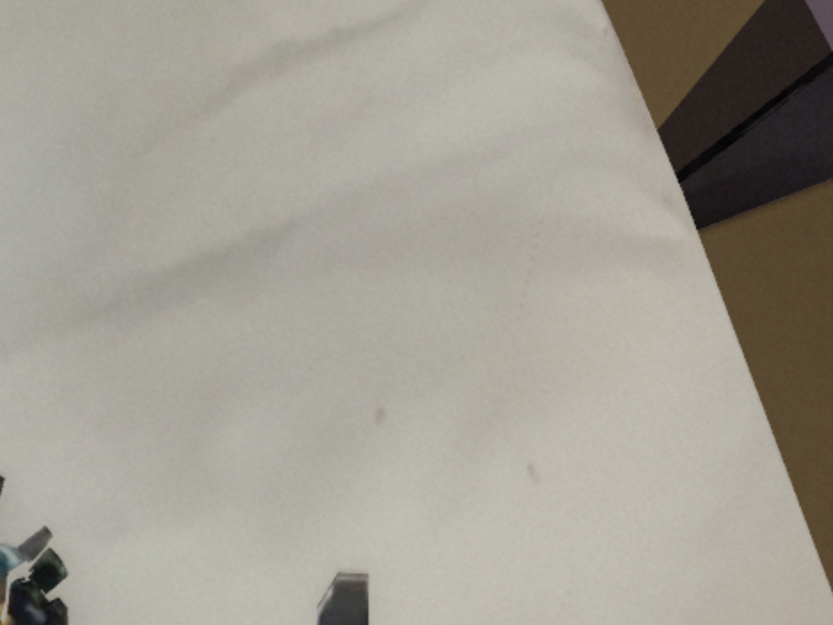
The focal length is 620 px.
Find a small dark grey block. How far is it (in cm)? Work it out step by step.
Location: (335, 606)
Opposite edges: (316, 614), (368, 614)
Apparent size = 368 - 316 = 52 px
Actual size ≈ 1.6 cm
Depth = focal length · actual size / apparent size = 620 · 1.6 / 52 = 19.1 cm
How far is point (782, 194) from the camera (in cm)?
63.0
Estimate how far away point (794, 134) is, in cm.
62.8
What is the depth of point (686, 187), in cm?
62.9
